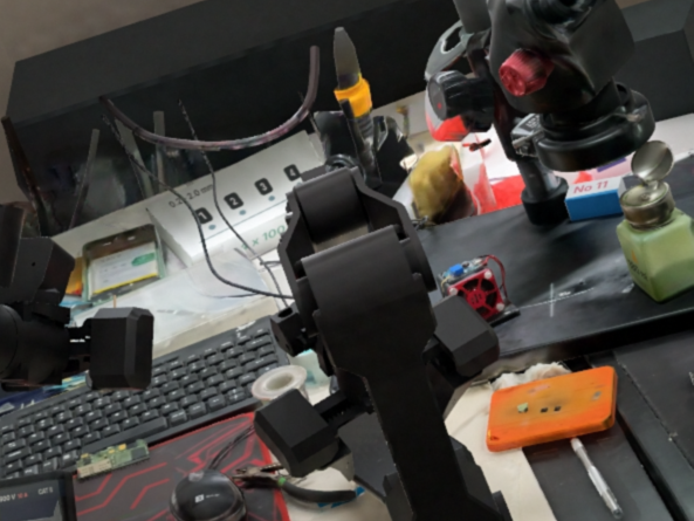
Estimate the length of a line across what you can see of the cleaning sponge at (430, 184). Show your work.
Physical span ≈ 7.1 cm
Edges: (417, 209), (454, 145)
Apparent span = √((454 − 417)² + (209 − 145)²) = 74 px
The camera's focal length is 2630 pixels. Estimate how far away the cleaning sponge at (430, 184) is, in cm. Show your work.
Depth = focal length × physical span / apparent span = 2630 × 7.1 / 74 = 252.3 cm
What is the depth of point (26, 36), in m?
3.038
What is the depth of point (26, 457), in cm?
230.4
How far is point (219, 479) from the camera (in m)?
2.107
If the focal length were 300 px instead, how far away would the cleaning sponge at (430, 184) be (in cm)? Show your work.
Depth = focal length × physical span / apparent span = 300 × 7.1 / 74 = 28.8 cm
